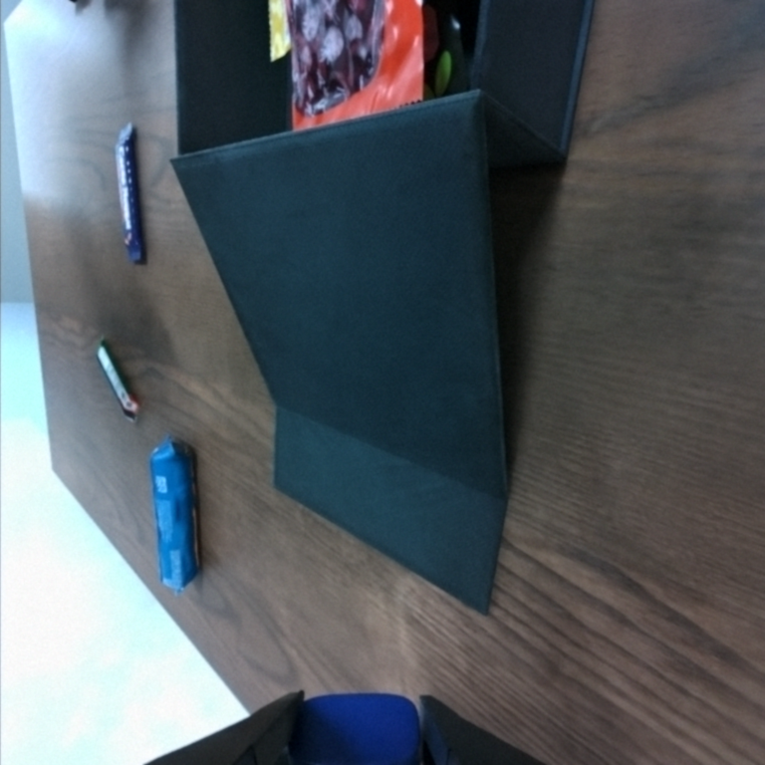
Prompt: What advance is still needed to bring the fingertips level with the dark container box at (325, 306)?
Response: 6 cm

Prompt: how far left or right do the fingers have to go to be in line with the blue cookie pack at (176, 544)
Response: left by 21 cm

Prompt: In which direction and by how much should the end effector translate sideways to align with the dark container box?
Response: left by 2 cm

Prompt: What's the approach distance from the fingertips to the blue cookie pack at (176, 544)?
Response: 31 cm

